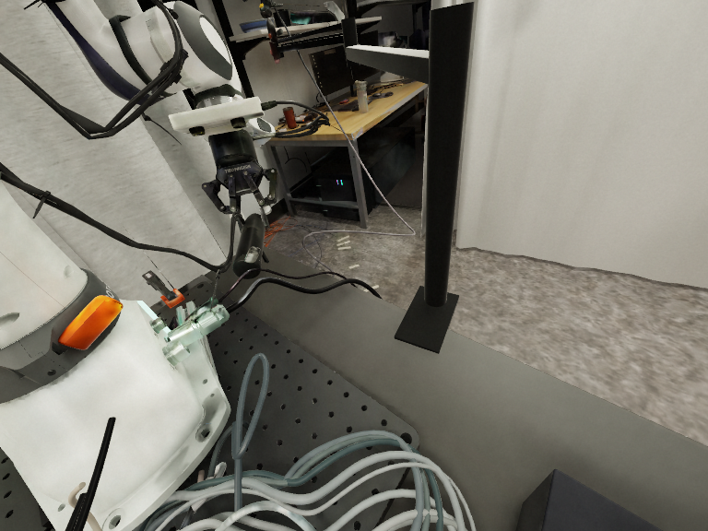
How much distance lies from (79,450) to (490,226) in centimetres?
197.7

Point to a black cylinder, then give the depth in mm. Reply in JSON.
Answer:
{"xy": [255, 231], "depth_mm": 469}

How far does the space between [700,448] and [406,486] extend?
254mm

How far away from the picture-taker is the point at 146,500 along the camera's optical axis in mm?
230

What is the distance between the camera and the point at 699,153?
1178mm

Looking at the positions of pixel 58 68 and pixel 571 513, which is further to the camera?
pixel 58 68

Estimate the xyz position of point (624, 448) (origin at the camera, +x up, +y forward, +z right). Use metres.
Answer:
(-0.162, 0.247, 0.240)

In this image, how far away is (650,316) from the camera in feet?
4.599

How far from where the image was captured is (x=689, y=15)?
38.37 inches

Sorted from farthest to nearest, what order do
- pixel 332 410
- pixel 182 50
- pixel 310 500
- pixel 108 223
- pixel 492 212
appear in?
pixel 492 212
pixel 108 223
pixel 182 50
pixel 332 410
pixel 310 500

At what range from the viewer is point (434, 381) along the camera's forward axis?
321 mm

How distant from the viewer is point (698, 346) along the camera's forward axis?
4.126 feet

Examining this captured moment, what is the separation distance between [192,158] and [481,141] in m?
1.416

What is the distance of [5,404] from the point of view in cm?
21.0

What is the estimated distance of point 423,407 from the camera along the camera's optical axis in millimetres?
301

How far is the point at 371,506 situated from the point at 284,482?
7.5 centimetres

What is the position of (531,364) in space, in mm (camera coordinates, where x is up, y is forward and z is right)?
(-463, 1301, 830)

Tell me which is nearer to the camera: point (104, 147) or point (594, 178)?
point (104, 147)
